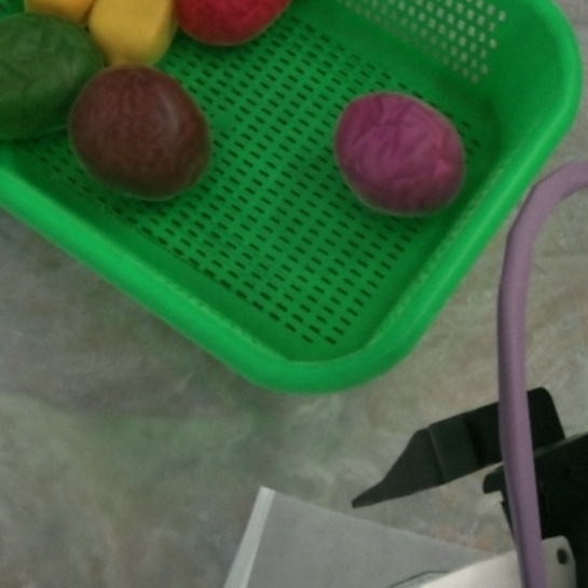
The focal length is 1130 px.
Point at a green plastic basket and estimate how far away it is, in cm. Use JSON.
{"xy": [411, 292], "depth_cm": 59.3}
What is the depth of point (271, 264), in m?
0.665
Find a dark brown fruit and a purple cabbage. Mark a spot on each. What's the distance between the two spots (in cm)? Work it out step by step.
Dark brown fruit: at (120, 145), depth ≈ 62.3 cm
Purple cabbage: at (401, 132), depth ≈ 61.2 cm
Difference in the image plane ≈ 15.5 cm
Depth difference = 62.3 − 61.2 = 1.1 cm
Straight-line distance = √(difference in the image plane² + depth difference²) = √(15.5² + 1.1²) = 15.5 cm
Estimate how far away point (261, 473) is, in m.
0.629
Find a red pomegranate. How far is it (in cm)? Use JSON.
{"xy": [210, 2], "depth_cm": 67.1}
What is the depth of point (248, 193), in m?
0.681
